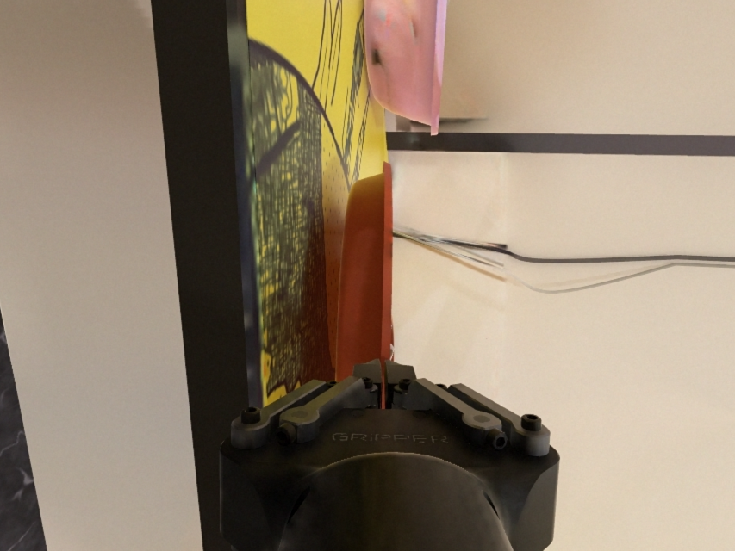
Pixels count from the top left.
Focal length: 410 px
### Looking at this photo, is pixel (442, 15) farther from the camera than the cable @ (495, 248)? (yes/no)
No

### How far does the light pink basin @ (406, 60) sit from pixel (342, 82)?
Approx. 0.107 metres

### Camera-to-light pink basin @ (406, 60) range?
Approx. 0.420 metres

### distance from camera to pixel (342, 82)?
Approx. 0.351 metres

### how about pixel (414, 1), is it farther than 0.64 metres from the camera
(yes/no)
No

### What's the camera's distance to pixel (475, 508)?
Approx. 0.076 metres

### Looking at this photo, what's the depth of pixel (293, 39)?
Approx. 0.227 metres

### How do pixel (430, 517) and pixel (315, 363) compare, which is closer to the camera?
Pixel (430, 517)

